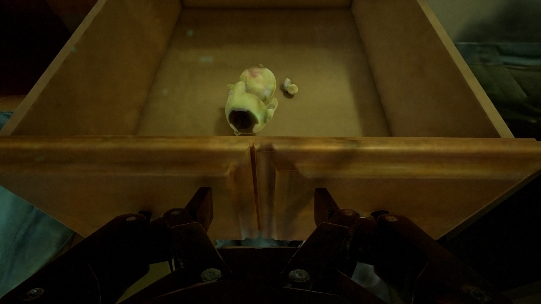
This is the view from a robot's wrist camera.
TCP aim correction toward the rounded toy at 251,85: 0.02 m left, then 0.07 m up
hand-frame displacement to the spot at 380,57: 0.15 m right, then 0.11 m up, then 0.22 m forward
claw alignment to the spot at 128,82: 0.16 m left, then 0.08 m up
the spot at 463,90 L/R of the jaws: right
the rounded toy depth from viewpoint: 0.29 m
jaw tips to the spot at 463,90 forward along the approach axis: 0.04 m
